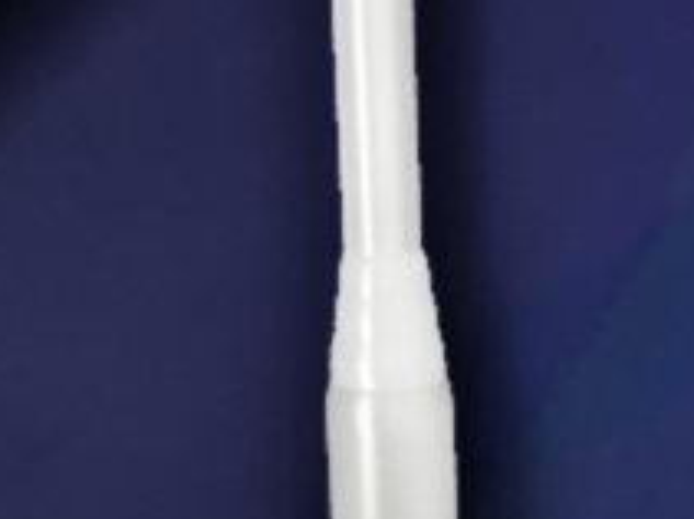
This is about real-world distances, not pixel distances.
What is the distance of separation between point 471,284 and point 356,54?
17mm

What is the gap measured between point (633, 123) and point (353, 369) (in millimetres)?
23

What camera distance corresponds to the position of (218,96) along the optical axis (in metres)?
0.104

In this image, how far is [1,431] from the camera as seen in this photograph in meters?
0.109

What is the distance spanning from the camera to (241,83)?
4.10 inches

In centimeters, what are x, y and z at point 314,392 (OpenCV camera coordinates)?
(-0.2, 0.9, 10.6)

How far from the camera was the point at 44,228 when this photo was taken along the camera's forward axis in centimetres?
10.7

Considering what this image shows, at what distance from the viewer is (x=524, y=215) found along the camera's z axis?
0.339 feet

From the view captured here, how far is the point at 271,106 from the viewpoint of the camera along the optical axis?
4.10 inches

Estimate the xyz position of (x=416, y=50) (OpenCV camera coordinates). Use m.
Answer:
(0.004, -0.013, 0.103)

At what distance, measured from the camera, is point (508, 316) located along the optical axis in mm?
104

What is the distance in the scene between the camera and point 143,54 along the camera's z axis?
0.343 ft

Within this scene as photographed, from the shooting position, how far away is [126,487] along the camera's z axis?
0.109 metres

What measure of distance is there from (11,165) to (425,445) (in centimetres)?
3.2

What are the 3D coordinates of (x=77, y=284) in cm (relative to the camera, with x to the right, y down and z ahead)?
(-1.7, 0.2, 10.7)
